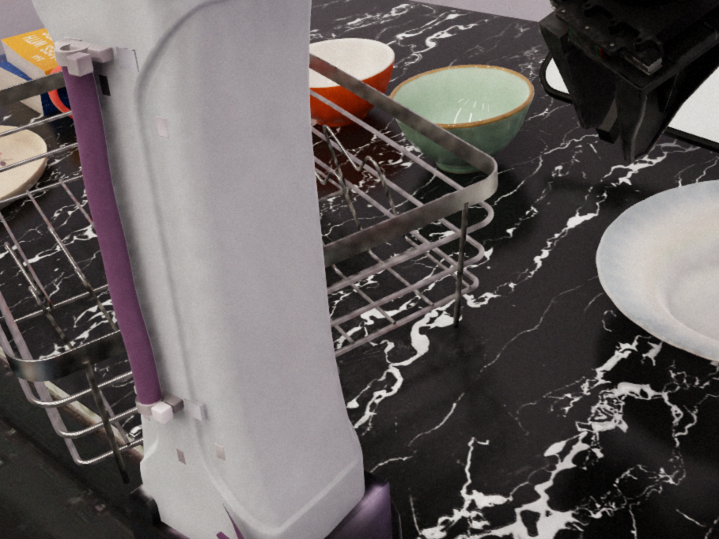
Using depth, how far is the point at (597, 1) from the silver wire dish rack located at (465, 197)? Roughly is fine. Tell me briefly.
The distance is about 13 cm.
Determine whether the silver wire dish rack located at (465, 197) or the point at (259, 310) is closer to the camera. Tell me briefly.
The point at (259, 310), by the look of it.
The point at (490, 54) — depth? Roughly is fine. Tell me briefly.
I'd estimate 103 cm.
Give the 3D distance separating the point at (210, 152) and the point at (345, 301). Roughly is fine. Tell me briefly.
About 45 cm, straight-line.
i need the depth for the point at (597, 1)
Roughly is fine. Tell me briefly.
Depth: 50 cm.
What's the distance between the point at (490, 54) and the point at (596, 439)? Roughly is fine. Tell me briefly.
Around 59 cm, point to point.
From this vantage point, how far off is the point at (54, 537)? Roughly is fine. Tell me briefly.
Somewhere near 52 cm.
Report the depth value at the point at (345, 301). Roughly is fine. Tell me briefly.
I'd estimate 68 cm.
